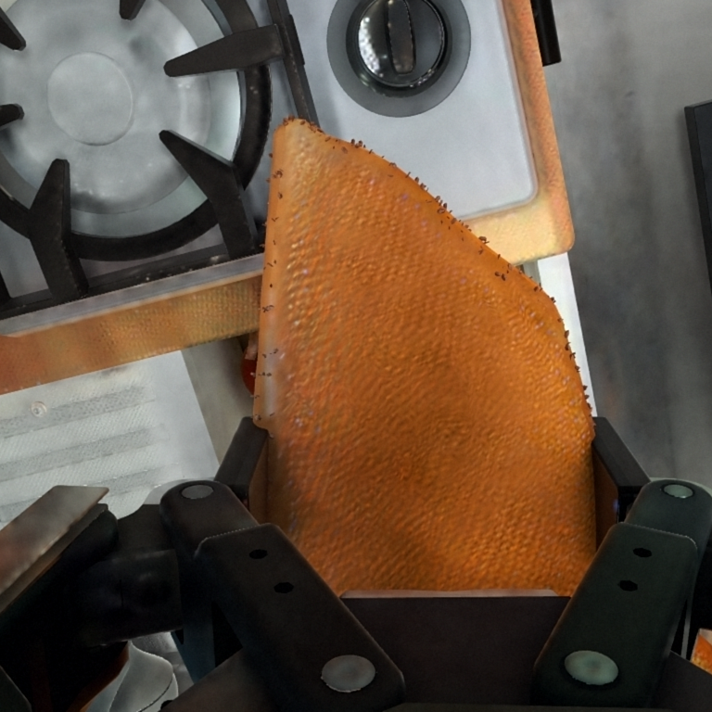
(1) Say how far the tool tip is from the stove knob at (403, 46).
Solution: 14.5 centimetres
